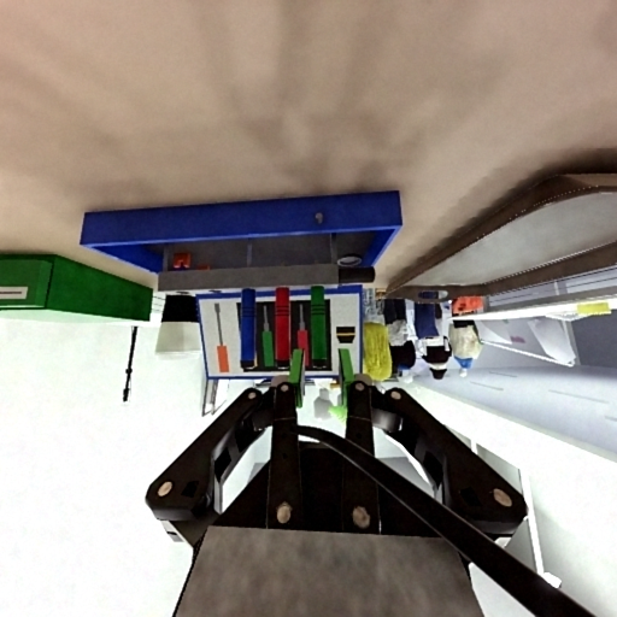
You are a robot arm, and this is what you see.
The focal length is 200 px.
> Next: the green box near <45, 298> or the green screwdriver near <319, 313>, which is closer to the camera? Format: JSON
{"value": "green screwdriver"}
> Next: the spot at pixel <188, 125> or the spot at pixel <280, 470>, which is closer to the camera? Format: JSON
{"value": "spot at pixel <280, 470>"}
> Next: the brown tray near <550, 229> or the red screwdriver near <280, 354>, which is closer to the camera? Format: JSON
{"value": "red screwdriver"}
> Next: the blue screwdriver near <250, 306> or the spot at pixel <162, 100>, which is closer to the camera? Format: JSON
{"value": "spot at pixel <162, 100>"}
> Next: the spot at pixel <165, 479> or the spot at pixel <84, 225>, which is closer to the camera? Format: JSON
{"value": "spot at pixel <165, 479>"}
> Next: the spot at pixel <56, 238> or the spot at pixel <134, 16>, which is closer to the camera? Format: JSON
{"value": "spot at pixel <134, 16>"}
